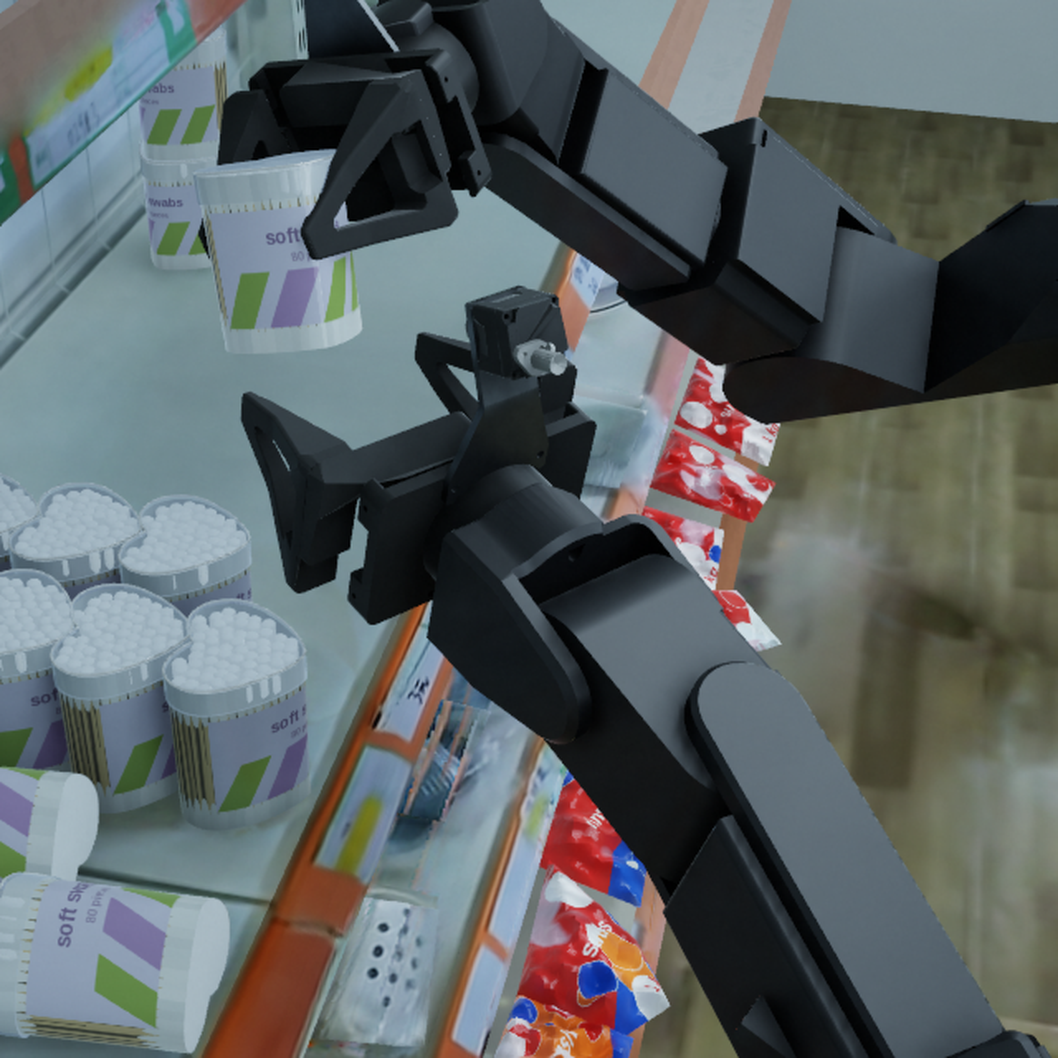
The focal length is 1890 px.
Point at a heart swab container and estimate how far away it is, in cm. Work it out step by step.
Location: (157, 997)
Edge pixels: (19, 954), (221, 978)
Span in the image = √((221 − 19)² + (978 − 954)²) = 203 px
Actual span ≈ 7.7 cm
Distance from the camera = focal length × actual span ÷ span in the image = 1890 × 7.7 ÷ 203 = 71.7 cm
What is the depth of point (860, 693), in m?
2.483
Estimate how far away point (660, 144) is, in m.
0.967
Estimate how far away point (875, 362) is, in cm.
104.9
